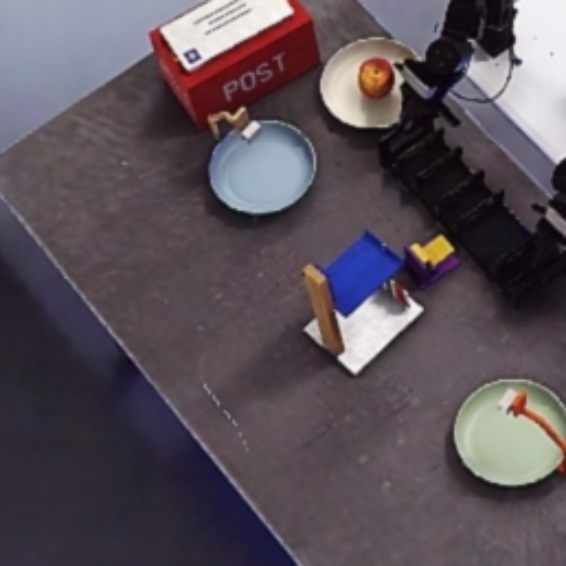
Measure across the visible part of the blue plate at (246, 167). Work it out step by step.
True size ≈ 19.5 cm
Opposite edges: (208, 167), (315, 167)
Size in pixels = 315 - 208 = 107 px
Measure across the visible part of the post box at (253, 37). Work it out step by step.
True size ≈ 29.8 cm
Opposite edges: (169, 86), (304, 9)
Size in pixels = √((304 - 169)² + (86 - 9)²) = 155 px
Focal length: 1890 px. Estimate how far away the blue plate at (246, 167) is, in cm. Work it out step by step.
Depth = focal length · true size / size in pixels = 1890 · 19.5 / 107 = 344.4 cm
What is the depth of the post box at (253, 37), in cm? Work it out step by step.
Depth = focal length · true size / size in pixels = 1890 · 29.8 / 155 = 363.4 cm
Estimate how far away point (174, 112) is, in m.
3.539
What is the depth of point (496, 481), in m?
3.143
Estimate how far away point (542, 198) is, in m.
3.384
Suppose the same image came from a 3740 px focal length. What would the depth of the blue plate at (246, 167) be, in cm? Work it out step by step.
Depth = focal length · true size / size in pixels = 3740 · 19.5 / 107 = 681.6 cm
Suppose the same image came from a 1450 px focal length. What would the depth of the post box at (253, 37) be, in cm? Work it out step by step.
Depth = focal length · true size / size in pixels = 1450 · 29.8 / 155 = 278.8 cm
